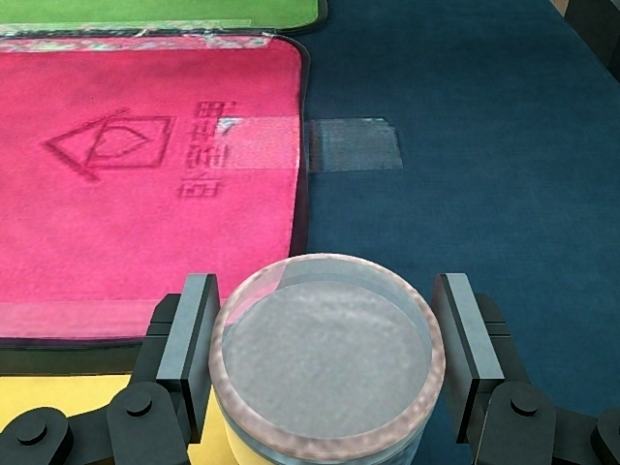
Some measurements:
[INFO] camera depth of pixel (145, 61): 40.1 cm
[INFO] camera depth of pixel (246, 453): 13.6 cm
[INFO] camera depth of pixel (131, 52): 41.2 cm
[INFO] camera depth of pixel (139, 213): 27.7 cm
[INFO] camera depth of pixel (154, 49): 41.3 cm
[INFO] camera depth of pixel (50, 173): 30.3 cm
